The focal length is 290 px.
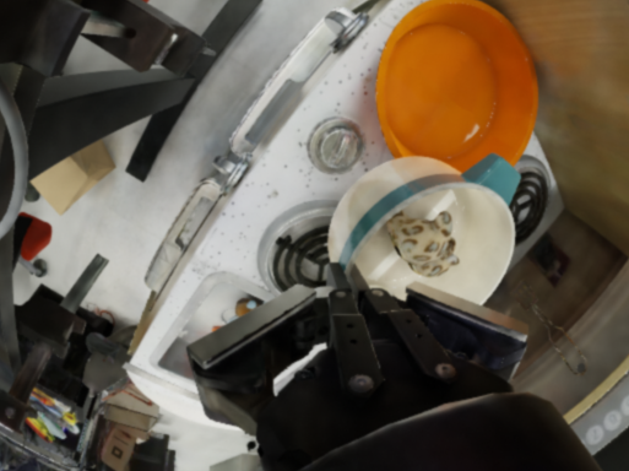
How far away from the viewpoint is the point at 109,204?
0.793 meters

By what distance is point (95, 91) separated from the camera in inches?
8.46

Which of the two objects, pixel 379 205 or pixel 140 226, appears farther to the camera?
pixel 140 226

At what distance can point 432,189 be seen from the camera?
133 mm

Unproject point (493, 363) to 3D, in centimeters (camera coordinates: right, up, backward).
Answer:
(6.6, -4.6, -8.6)

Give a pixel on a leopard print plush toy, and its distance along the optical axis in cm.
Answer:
[434,238], 17.3 cm

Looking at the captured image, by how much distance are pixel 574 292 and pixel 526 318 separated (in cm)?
7.9

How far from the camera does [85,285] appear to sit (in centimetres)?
24.6

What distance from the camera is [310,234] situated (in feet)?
0.904

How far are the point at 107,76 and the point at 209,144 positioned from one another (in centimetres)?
50.6

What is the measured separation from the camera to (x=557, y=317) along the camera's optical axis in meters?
0.287

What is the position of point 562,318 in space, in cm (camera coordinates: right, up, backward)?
(32.9, -10.8, -28.0)

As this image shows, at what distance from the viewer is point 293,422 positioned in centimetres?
6.1

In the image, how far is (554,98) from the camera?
0.602 feet

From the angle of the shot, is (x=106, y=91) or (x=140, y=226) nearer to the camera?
(x=106, y=91)

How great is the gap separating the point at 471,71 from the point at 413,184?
163 mm

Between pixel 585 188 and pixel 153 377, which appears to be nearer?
pixel 585 188

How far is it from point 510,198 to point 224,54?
753 mm
